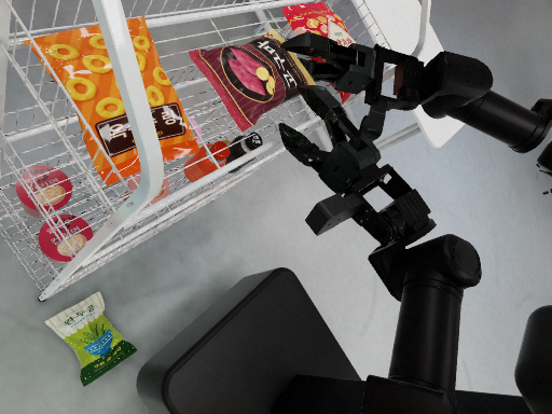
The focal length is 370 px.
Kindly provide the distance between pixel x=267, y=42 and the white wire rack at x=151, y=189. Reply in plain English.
417 millimetres or so.

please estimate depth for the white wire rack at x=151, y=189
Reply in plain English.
Estimated at 339 millimetres.

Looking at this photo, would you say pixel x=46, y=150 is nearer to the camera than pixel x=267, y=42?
nope

